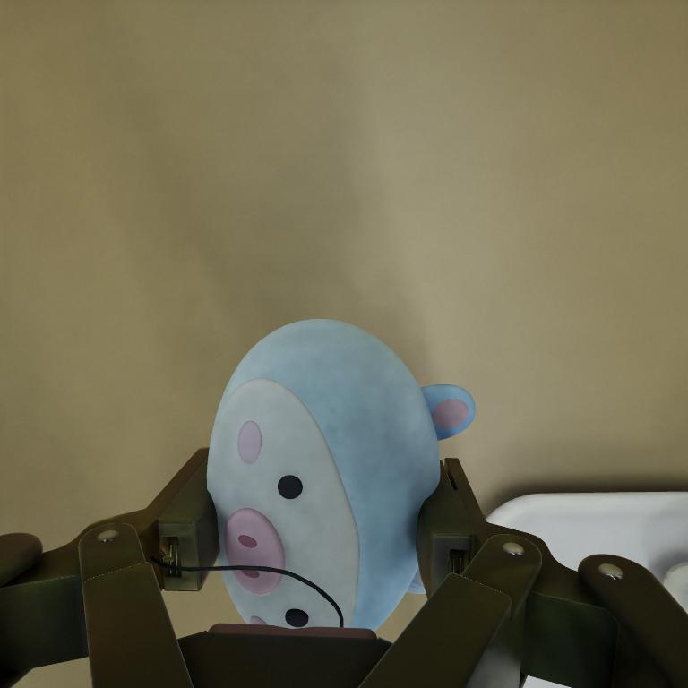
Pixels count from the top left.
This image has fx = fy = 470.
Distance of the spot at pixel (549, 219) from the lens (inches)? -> 8.9 in.
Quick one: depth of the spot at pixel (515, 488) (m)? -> 0.248 m.
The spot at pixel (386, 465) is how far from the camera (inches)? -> 4.8 in.
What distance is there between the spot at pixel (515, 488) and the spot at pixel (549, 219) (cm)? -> 13.8 cm.
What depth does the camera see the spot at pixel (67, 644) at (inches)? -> 3.9 in.
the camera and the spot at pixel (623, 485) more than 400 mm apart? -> No.
